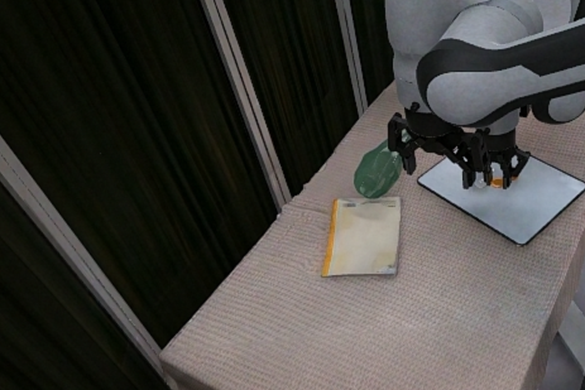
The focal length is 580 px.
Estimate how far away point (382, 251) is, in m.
1.186
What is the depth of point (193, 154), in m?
1.301
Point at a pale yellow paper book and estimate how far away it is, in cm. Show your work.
Pixel: (360, 236)
Edges: (328, 237), (400, 237)
Span in pixels = 400 − 328 = 72 px
True span ≈ 15.4 cm
Depth = focal length × true span ÷ span in pixels = 580 × 15.4 ÷ 72 = 124.1 cm
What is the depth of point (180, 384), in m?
1.150
